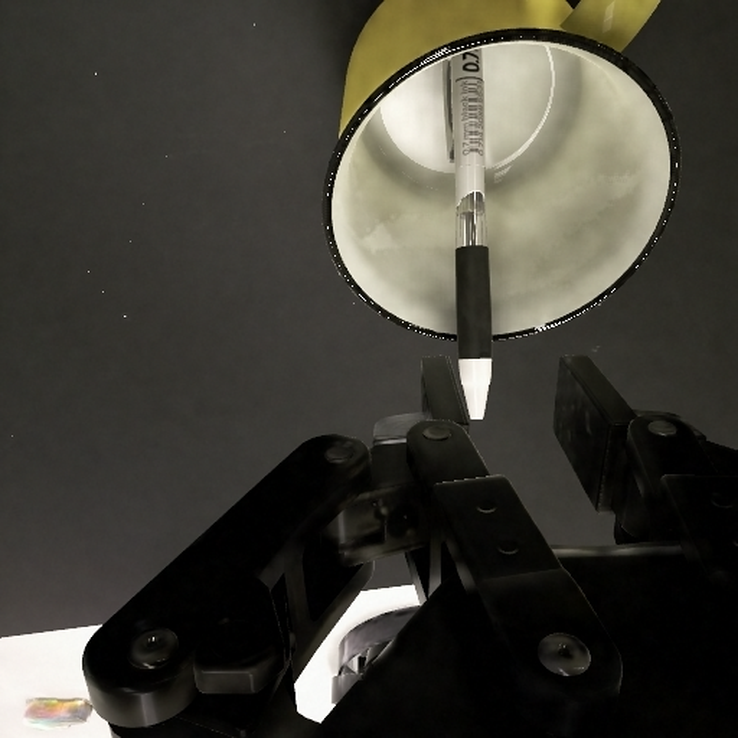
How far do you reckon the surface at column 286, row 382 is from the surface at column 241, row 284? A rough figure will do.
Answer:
3 in
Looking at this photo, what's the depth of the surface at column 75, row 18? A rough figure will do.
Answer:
9 in
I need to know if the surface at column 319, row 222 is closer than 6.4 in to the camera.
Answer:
nope
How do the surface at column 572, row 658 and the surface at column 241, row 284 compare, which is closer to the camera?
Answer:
the surface at column 572, row 658
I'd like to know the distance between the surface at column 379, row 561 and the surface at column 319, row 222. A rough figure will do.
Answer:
11 in
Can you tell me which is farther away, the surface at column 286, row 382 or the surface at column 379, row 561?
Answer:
the surface at column 379, row 561
